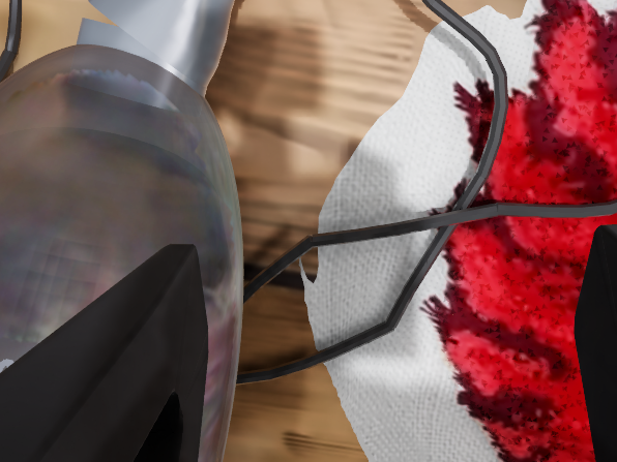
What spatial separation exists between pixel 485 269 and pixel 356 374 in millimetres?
74

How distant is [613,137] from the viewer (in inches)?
12.49

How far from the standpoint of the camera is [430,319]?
1.122 feet

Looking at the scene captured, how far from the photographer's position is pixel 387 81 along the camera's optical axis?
0.332m

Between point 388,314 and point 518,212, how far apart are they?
71 millimetres

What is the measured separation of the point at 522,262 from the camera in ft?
1.068

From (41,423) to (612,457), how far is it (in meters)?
0.051

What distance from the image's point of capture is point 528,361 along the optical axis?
1.080 ft

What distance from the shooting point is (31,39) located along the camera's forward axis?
1.113 feet

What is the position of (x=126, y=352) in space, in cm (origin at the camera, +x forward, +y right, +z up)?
(5.6, -1.3, -0.8)

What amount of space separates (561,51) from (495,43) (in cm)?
2.7

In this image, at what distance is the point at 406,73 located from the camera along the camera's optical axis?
331 millimetres

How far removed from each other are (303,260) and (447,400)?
0.088 metres

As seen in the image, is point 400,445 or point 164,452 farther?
point 400,445

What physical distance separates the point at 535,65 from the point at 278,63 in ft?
0.353

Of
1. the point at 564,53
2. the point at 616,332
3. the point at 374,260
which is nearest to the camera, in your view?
the point at 616,332

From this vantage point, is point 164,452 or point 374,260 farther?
point 374,260

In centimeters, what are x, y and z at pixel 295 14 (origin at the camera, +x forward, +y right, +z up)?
(33.0, -0.5, 9.1)

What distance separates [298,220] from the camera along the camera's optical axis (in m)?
0.344

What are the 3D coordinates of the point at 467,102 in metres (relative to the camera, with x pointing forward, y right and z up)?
(0.325, 0.066, 0.054)

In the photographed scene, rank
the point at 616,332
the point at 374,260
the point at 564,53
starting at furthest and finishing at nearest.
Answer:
the point at 374,260 → the point at 564,53 → the point at 616,332

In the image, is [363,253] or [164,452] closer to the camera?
[164,452]

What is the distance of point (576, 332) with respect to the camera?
8.2cm
